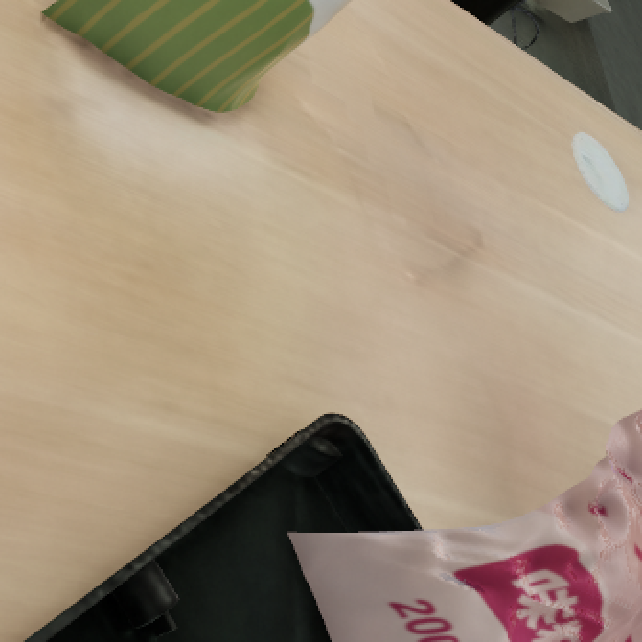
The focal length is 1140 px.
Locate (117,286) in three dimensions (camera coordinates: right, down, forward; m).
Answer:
(-0.092, -0.016, 0.509)

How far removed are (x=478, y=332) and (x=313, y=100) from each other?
17.7 cm

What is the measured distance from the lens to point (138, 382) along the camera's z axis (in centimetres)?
49.3

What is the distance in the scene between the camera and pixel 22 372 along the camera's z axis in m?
0.450

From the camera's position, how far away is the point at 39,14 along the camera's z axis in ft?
1.814

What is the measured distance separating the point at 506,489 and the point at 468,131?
0.292m

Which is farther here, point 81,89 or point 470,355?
point 470,355

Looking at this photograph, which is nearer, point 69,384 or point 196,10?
point 69,384

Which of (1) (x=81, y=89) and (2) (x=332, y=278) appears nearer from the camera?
(1) (x=81, y=89)

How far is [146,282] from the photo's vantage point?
523mm

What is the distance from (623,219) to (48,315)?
2.041 ft

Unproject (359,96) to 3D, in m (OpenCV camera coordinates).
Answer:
(0.025, -0.146, 0.741)

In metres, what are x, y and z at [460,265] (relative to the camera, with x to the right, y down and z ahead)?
(0.090, -0.036, 0.737)

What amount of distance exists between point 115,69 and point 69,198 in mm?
97

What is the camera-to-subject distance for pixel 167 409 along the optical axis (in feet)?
1.633

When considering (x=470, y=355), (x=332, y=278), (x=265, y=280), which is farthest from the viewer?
(x=470, y=355)

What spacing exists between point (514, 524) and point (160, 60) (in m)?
0.300

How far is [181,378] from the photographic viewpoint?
51.2 centimetres

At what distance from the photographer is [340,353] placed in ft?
1.983

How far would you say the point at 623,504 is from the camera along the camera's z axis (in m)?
0.404

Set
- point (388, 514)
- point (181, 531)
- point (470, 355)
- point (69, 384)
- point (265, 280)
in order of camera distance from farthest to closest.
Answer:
point (470, 355) → point (265, 280) → point (388, 514) → point (69, 384) → point (181, 531)

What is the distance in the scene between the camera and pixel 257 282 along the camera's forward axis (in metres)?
0.581

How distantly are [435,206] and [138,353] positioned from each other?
0.307 metres
